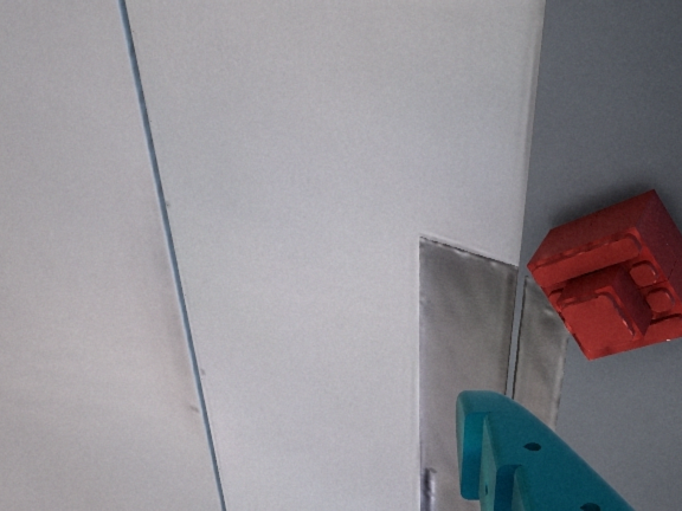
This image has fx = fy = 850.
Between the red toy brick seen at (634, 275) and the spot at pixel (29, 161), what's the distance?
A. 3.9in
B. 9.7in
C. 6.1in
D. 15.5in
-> B
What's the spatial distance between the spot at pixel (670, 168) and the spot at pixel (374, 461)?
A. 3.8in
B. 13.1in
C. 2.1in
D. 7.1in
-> D
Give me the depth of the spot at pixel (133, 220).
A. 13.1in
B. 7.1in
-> A
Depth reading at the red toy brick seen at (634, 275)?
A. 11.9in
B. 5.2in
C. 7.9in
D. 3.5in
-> C
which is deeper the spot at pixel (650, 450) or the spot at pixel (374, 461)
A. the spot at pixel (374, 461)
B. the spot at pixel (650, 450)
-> A
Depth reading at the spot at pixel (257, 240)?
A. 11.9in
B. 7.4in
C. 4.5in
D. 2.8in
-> A
